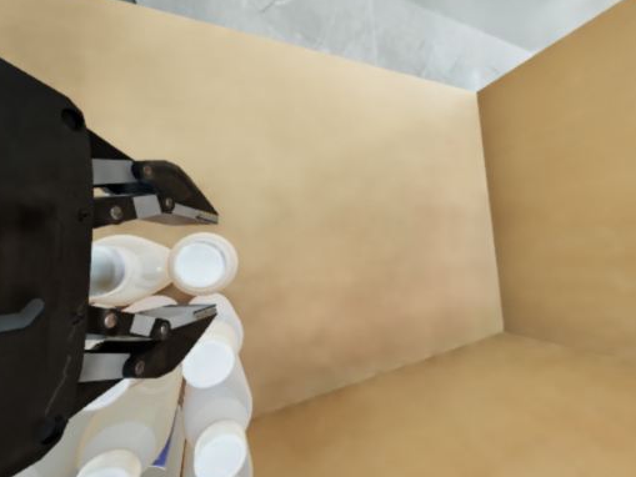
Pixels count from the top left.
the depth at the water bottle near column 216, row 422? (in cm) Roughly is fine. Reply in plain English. Looking through the camera, the water bottle near column 216, row 422 is about 21 cm away.
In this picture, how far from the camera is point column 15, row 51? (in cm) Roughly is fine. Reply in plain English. Relative to the camera, point column 15, row 51 sits at a depth of 34 cm.
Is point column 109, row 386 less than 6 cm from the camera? no
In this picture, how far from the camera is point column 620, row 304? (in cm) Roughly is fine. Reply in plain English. Looking through the camera, point column 620, row 304 is about 40 cm away.
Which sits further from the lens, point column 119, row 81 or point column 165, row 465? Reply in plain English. Of point column 165, row 465 and point column 119, row 81, the one sitting further away is point column 119, row 81.
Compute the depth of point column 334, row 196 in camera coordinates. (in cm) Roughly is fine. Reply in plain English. From the lens, point column 334, row 196 is about 46 cm away.
